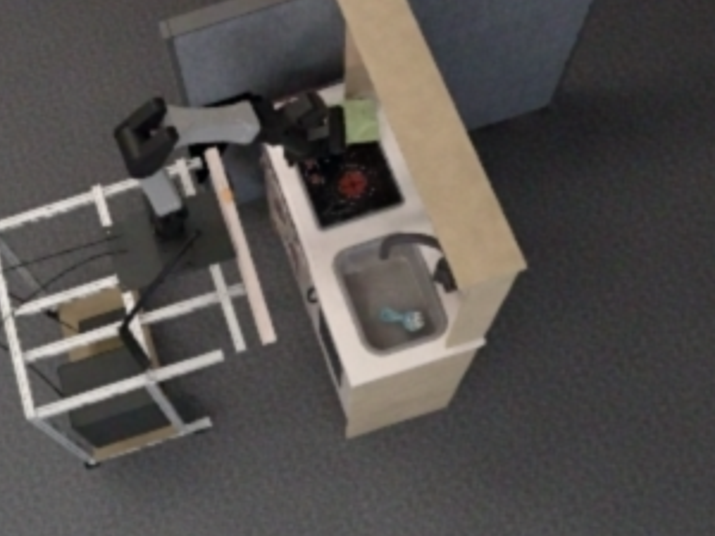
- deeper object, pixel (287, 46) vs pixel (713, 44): pixel (713, 44)
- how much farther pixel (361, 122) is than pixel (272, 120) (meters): 0.35
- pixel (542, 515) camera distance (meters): 2.52
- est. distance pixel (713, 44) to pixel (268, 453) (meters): 1.76
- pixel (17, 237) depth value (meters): 2.74
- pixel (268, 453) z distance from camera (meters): 2.55
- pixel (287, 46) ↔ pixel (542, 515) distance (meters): 1.32
